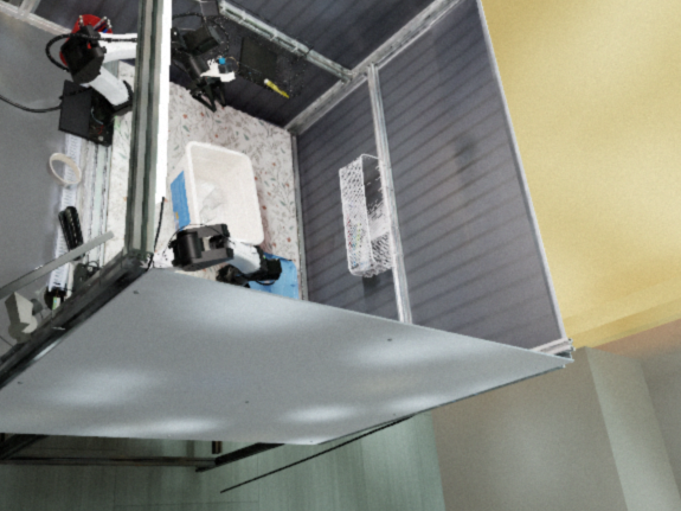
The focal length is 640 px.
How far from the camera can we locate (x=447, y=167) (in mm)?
1935

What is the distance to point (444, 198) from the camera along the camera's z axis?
6.283ft

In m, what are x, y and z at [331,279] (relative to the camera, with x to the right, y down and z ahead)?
(-0.032, 0.083, 2.268)

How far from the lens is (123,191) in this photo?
1.982 m

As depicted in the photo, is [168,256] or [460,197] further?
[460,197]

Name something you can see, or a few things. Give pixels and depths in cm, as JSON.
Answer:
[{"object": "black stapler", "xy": [76, 240], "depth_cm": 176.7}, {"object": "white mesh basket", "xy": [355, 208], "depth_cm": 203.1}]

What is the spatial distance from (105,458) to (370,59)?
1.663m

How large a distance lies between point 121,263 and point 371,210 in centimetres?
129.1

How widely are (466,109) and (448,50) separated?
0.260 metres

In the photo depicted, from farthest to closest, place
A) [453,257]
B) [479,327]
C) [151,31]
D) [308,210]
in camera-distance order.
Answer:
1. [308,210]
2. [453,257]
3. [479,327]
4. [151,31]

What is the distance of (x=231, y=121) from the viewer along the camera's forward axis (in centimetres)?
240.4

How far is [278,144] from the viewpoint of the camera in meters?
2.528

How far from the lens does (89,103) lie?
200.7cm

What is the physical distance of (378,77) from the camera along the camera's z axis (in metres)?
2.302

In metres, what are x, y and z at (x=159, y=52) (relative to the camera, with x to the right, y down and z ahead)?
(-0.281, -0.315, 1.012)

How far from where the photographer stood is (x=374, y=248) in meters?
2.121

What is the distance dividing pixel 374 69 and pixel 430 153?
49.6 centimetres

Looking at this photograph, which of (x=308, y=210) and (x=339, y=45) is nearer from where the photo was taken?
(x=339, y=45)
